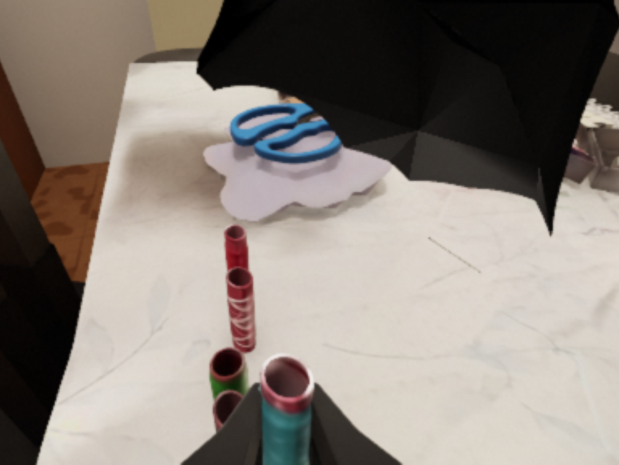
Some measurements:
Relative to the camera, the spot at (415, 286) sits at a depth of 279 millimetres.
Measured from the camera, the spot at (232, 110) is 499 millimetres away.
Of the red thread spool at (236, 252) and the blue handled scissors at (299, 129), the shallower in depth is the red thread spool.
The blue handled scissors at (299, 129) and the spot at (302, 54) are 334 millimetres apart.
The depth of the spot at (302, 54) is 17 millimetres.
